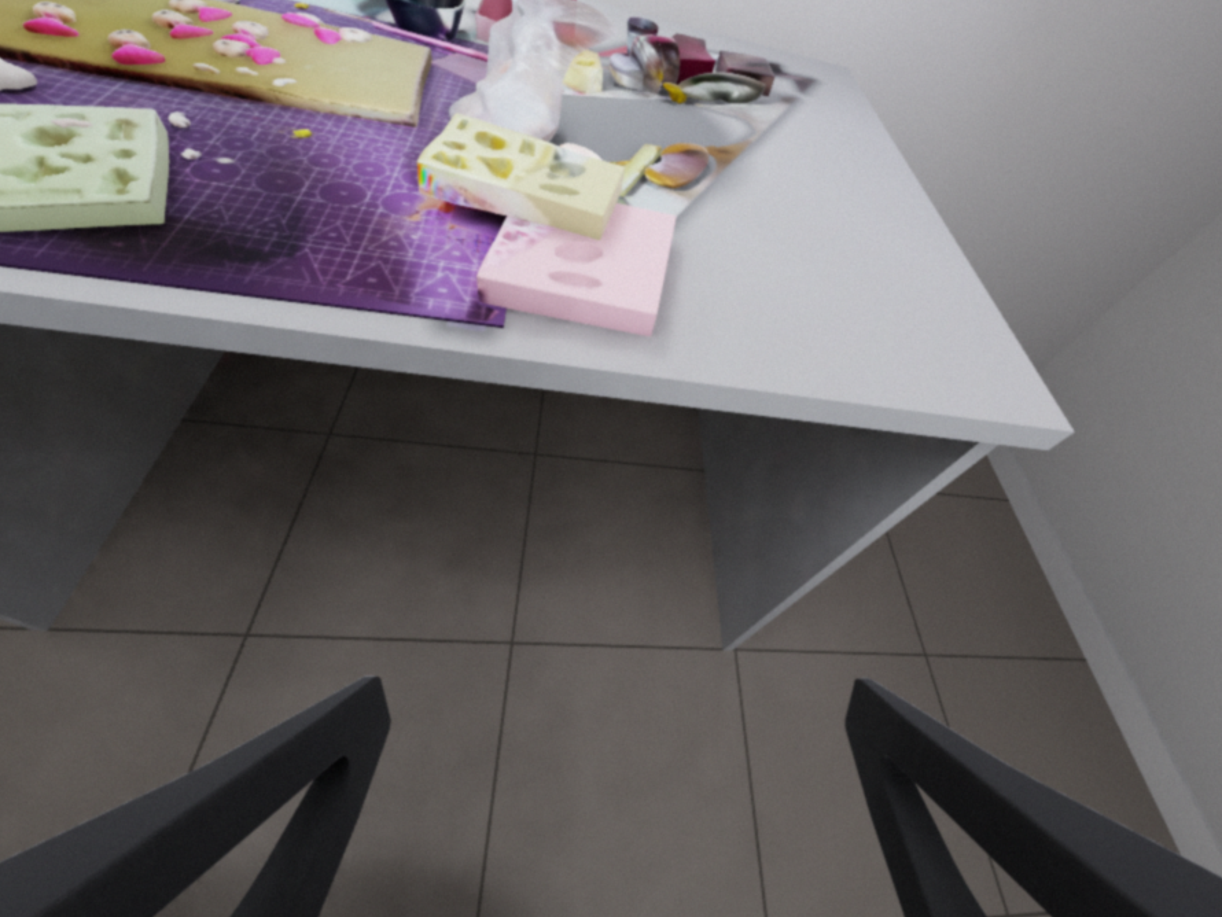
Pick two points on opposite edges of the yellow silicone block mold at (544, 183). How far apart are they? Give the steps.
Real span ≈ 13.2 cm
Edge pixels: (424, 149), (616, 204)
Apparent span = √((616 − 424)² + (204 − 149)²) = 200 px
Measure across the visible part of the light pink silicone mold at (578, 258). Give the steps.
Real span ≈ 11.7 cm
Edge pixels: (493, 242), (664, 275)
Apparent span = √((664 − 493)² + (275 − 242)²) = 174 px
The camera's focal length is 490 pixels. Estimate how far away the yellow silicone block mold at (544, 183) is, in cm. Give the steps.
Distance = focal length × real span ÷ apparent span = 490 × 13.2 ÷ 200 = 32.3 cm
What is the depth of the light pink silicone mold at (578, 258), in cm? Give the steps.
Distance = focal length × real span ÷ apparent span = 490 × 11.7 ÷ 174 = 32.9 cm
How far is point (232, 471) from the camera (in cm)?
99.8
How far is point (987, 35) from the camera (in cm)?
75.6
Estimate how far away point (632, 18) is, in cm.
56.2
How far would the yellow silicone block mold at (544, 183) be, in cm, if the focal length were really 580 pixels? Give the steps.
Distance = focal length × real span ÷ apparent span = 580 × 13.2 ÷ 200 = 38.3 cm
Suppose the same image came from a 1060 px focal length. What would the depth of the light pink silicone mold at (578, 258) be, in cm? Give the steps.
Distance = focal length × real span ÷ apparent span = 1060 × 11.7 ÷ 174 = 71.3 cm
